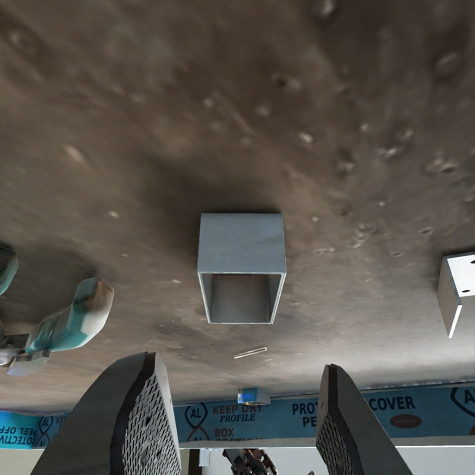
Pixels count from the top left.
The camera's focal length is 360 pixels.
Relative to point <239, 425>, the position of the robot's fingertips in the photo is higher.
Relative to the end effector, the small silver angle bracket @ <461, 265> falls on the right.
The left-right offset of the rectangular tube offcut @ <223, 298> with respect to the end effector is 0.008 m left.
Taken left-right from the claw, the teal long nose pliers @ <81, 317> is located 0.062 m left.
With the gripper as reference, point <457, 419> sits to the right.
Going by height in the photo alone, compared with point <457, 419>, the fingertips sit higher.
